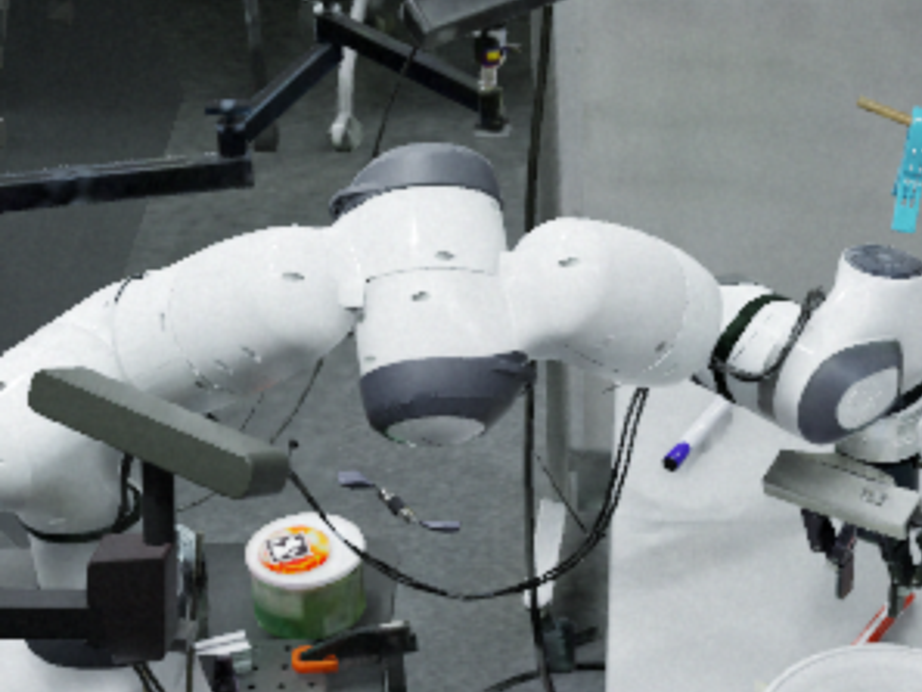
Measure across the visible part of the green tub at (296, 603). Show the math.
Real size ≈ 11.6 cm
Edges: (296, 515), (317, 638)
Size in the image = √((317 - 296)² + (638 - 515)²) = 125 px
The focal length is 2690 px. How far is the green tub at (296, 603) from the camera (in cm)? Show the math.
Depth = focal length × real size / size in the image = 2690 × 11.6 / 125 = 249.6 cm
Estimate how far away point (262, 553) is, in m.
2.37
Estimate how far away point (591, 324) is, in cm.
189.2
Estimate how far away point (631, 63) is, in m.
3.36
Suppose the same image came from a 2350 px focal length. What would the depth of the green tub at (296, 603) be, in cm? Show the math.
Depth = focal length × real size / size in the image = 2350 × 11.6 / 125 = 218.1 cm
